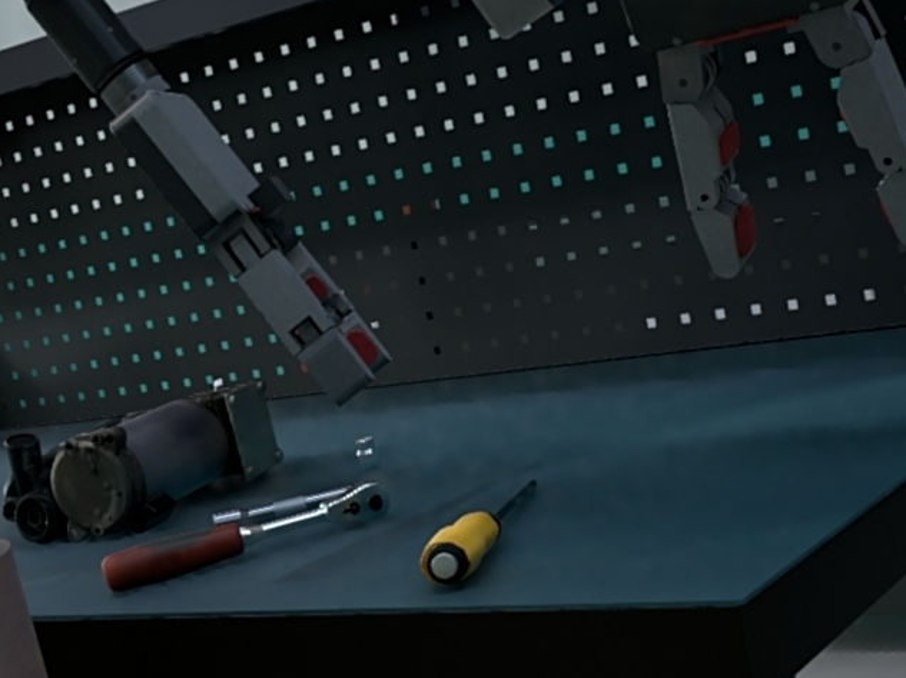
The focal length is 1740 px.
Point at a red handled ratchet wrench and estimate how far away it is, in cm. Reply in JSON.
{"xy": [219, 545], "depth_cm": 116.1}
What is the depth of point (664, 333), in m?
1.676
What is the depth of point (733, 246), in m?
1.131
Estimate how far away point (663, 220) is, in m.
1.639
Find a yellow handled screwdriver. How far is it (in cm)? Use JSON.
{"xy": [453, 549], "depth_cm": 96.5}
